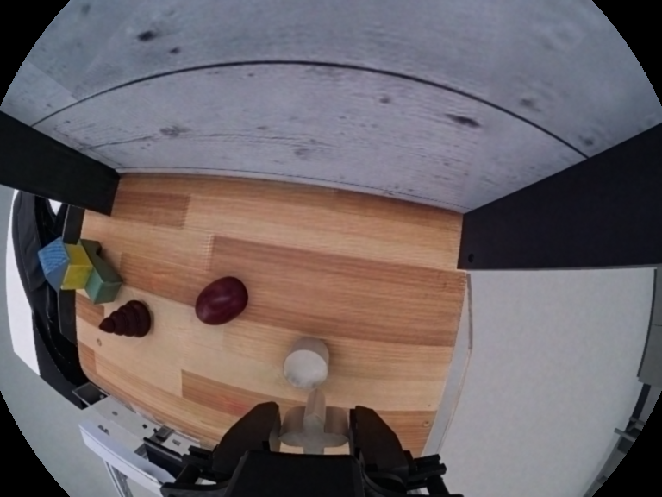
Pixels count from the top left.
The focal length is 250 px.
Query: Must the end effector translate rightward to align with the dark red cone? Reply YES or NO.
Result: NO
Query: does the gripper's pointing line pass within 0.5in of the wooden cylinder
Reply YES or NO.
Result: NO
Query: what move, relative to the hand itself, reaches the yellow block seen at (x=78, y=256)
Report lengths in inches.
Result: Left: 8.3in, up: 3.3in and forward: 1.0in
Query: Fingertips: closer than 2.3in to the dark red egg? Reply YES or NO.
Result: NO
Query: alignment move for the green arch block seen at (x=107, y=283), in inches?
Result: Left: 7.4in and up: 2.4in
Query: In gripper-forward terms, how far away is the dark red cone from the tips, in inches?
Result: About 1.3in
Query: Is moving up or moving down in the wrist cam view what aims the gripper at the dark red cone?
Result: Up
